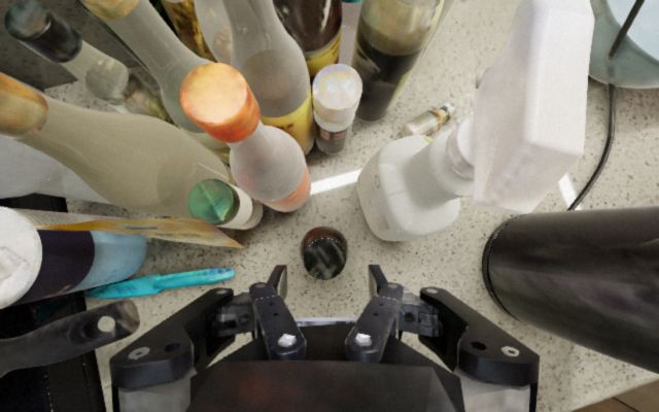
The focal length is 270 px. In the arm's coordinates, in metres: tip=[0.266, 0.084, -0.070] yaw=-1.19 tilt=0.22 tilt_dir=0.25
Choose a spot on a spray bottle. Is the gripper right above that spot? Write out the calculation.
Spray bottle: pixel (417, 201)
Spot straight below the gripper: (327, 274)
Offset right in the picture ≈ 0.071 m
Offset up in the picture ≈ 0.056 m
Picture right, in the arm's axes = (cos(yaw), sin(yaw)) = (cos(-1.19), sin(-1.19)) = (0.372, -0.928)
Picture up, in the arm's axes = (-sin(yaw), cos(yaw)) = (0.928, 0.372)
Move = offset right × picture right + offset up × picture up = 0.071 × (0.372, -0.928) + 0.056 × (0.928, 0.372) = (0.078, -0.045) m
New position = tip + move = (0.266, 0.084) + (0.078, -0.045) = (0.344, 0.039) m
Length of the move = √(0.078² + (-0.045)²) = 0.090 m
Lined up (within 0.02 m)? 0.090 ≥ 0.02, so no
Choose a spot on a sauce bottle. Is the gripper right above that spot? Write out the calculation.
Sauce bottle: pixel (279, 158)
Spot straight below the gripper: (327, 274)
Offset right in the picture ≈ -0.036 m
Offset up in the picture ≈ 0.088 m
Picture right, in the arm's axes = (cos(yaw), sin(yaw)) = (cos(-1.19), sin(-1.19)) = (0.372, -0.928)
Picture up, in the arm's axes = (-sin(yaw), cos(yaw)) = (0.928, 0.372)
Move = offset right × picture right + offset up × picture up = -0.036 × (0.372, -0.928) + 0.088 × (0.928, 0.372) = (0.068, 0.066) m
New position = tip + move = (0.266, 0.084) + (0.068, 0.066) = (0.334, 0.150) m
Length of the move = √(0.068² + 0.066²) = 0.095 m
Lined up (within 0.02 m)? 0.095 ≥ 0.02, so no
